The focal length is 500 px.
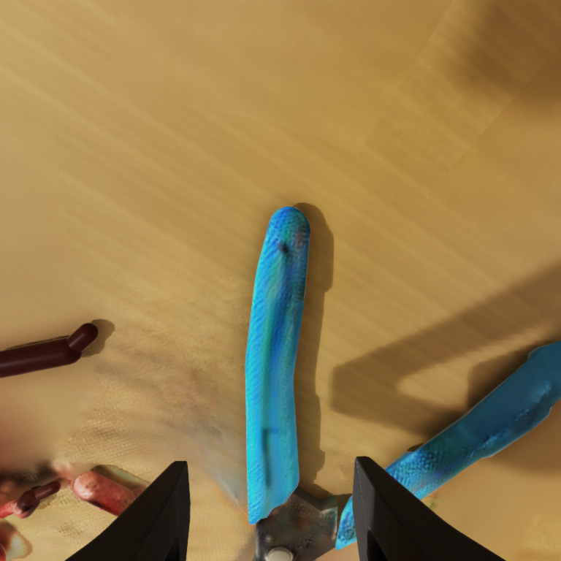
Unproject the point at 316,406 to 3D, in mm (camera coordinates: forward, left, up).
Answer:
(143, -10, -36)

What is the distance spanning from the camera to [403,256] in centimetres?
12.9

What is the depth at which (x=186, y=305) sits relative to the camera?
0.430 ft

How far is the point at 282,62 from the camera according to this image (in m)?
0.112

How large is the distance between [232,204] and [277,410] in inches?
2.18

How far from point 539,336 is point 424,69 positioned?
7.8 cm

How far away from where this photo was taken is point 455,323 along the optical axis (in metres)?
0.136

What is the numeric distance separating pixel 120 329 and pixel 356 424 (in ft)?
0.236

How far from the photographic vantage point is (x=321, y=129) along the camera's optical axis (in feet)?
0.384

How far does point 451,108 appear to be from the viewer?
117 millimetres

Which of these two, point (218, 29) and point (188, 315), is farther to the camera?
point (188, 315)

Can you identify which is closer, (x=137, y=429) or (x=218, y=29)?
(x=218, y=29)

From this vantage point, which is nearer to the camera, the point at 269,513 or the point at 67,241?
the point at 67,241

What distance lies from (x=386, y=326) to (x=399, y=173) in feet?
0.134

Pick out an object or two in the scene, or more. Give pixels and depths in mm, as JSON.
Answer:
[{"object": "blue pliers", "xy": [269, 451], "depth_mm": 137}]

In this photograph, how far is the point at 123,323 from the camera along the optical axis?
13.2 centimetres

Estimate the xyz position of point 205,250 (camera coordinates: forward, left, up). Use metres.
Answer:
(0.126, 0.019, 0.007)

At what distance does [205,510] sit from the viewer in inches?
6.09
